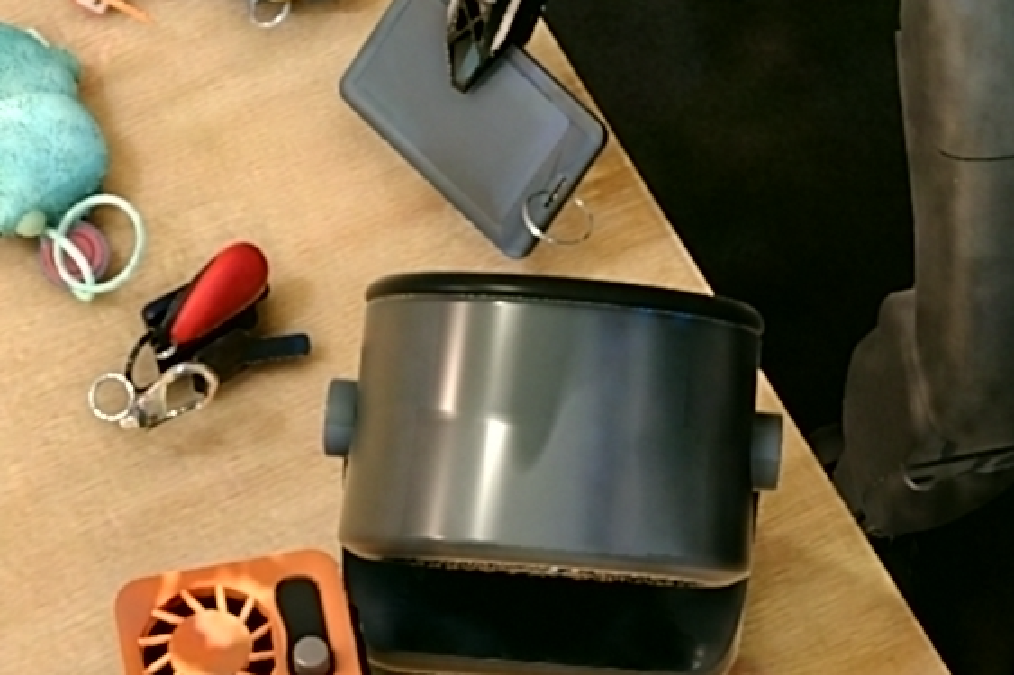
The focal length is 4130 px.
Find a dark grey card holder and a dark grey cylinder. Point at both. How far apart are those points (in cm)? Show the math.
Dark grey card holder: at (525, 152), depth ≈ 162.2 cm
Dark grey cylinder: at (487, 468), depth ≈ 141.5 cm
Difference across the image ≈ 10.7 cm
Depth difference = 162.2 - 141.5 = 20.7 cm
Distance = √(difference across the image² + depth difference²) = √(10.7² + 20.7²) = 23.3 cm
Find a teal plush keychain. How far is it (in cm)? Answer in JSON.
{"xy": [56, 173], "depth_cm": 163.3}
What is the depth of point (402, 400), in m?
1.44
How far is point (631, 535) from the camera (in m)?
1.42
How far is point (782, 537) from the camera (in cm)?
158.5
